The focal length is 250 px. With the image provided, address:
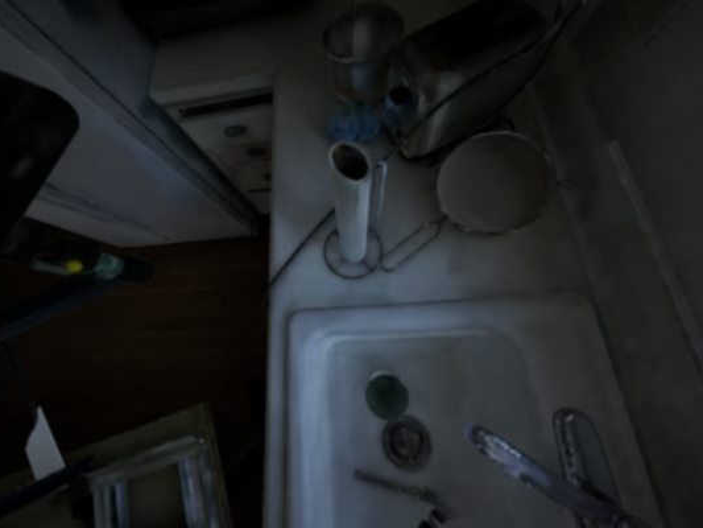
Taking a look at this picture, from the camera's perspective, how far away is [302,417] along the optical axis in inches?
17.38

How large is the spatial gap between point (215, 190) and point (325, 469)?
112.2 centimetres

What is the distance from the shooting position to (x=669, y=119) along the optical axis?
406 mm

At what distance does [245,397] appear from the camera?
129.5cm

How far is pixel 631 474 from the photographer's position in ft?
1.370

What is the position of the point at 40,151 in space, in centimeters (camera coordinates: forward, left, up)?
(12.4, 18.5, 6.7)

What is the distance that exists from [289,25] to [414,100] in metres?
0.600

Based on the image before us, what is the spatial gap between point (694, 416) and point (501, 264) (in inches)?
11.65

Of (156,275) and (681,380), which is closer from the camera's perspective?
(681,380)

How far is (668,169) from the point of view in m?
0.412

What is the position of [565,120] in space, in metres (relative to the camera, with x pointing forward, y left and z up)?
(0.552, -0.418, 0.287)

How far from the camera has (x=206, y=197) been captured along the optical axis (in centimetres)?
98.5

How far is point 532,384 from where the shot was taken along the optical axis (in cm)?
45.8

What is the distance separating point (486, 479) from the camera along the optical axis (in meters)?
0.572

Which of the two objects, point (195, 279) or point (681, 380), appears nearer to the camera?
point (681, 380)

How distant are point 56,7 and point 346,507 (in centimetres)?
131.3

